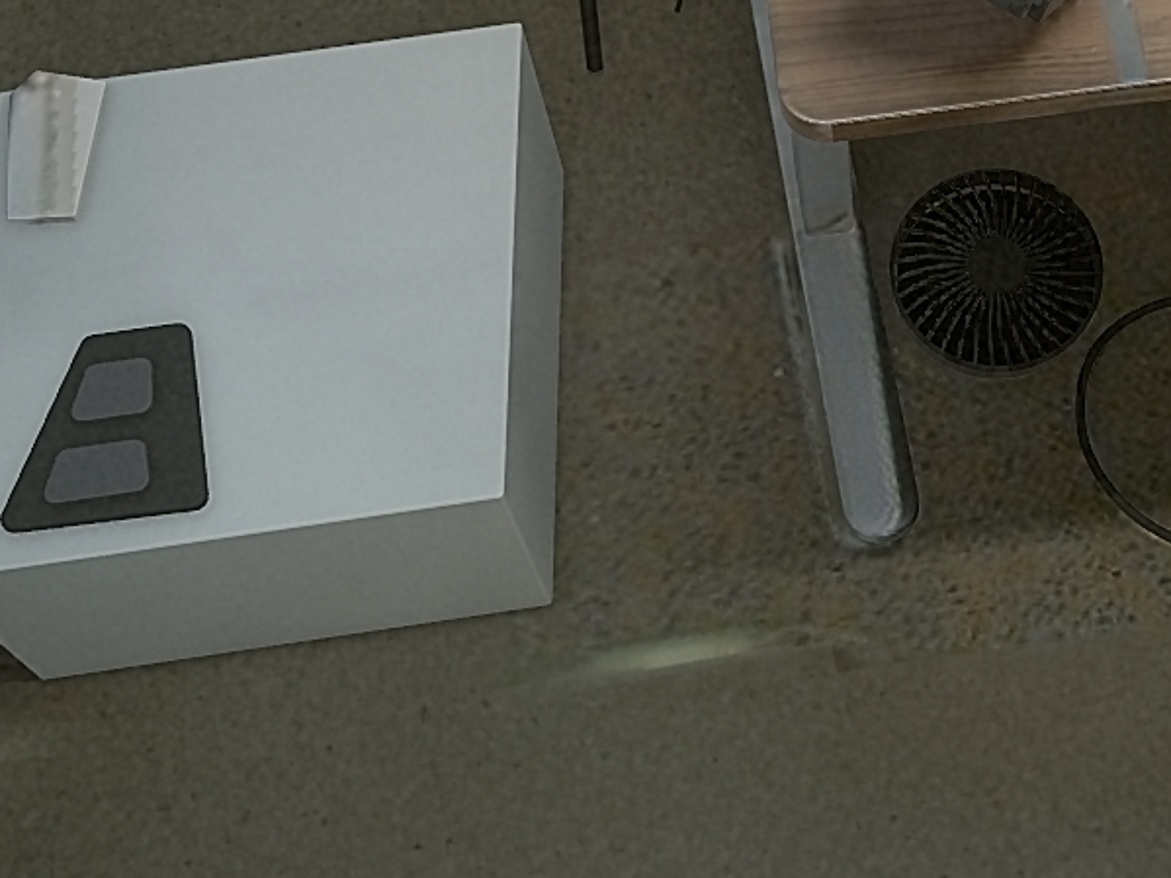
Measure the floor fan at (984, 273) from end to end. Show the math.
Actual size ≈ 20.8 cm
Edges: (889, 273), (1104, 273)
Size in the image = 1104 - 889 = 215 px
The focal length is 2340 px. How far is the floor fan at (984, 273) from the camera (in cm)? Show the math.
Depth = focal length × actual size / size in the image = 2340 × 20.8 / 215 = 226.4 cm
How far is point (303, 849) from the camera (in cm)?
208.9
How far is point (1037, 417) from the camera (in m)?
2.274
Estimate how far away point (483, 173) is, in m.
2.086
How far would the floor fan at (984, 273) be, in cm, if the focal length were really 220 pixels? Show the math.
Depth = focal length × actual size / size in the image = 220 × 20.8 / 215 = 21.3 cm
